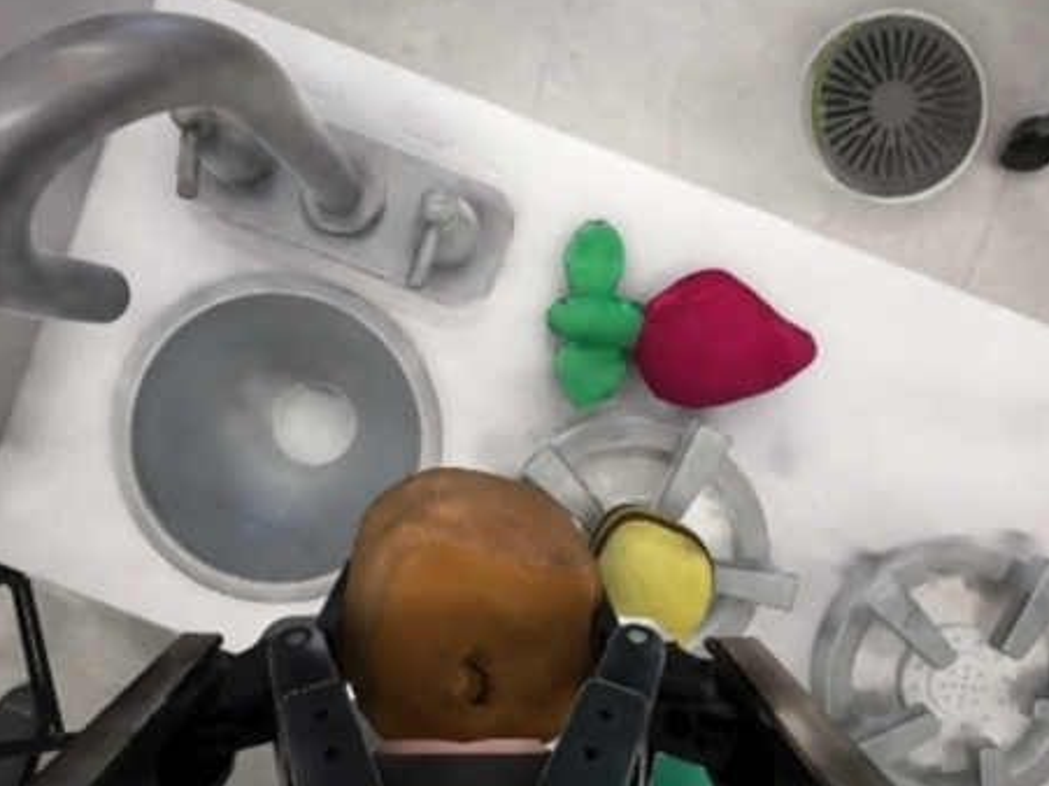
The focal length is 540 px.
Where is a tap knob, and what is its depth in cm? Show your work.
Location: (440, 245)
Opposite edges: (414, 236), (476, 245)
Size in the image = sqrt((476 - 414)**2 + (245 - 236)**2) = 63 px
Real size ~ 2.8 cm
Distance = focal length * real size / size in the image = 540 * 2.8 / 63 = 24.0 cm
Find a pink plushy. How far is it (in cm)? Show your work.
Location: (710, 315)
Opposite edges: (558, 300), (774, 388)
Size in the image = sqrt((774 - 558)**2 + (388 - 300)**2) = 233 px
Real size ~ 10.2 cm
Distance = focal length * real size / size in the image = 540 * 10.2 / 233 = 23.6 cm
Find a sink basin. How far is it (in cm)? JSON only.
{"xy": [268, 449], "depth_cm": 33.0}
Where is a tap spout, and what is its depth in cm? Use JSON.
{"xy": [47, 96], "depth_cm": 10.4}
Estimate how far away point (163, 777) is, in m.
0.112
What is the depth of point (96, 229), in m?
0.267
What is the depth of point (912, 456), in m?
0.268
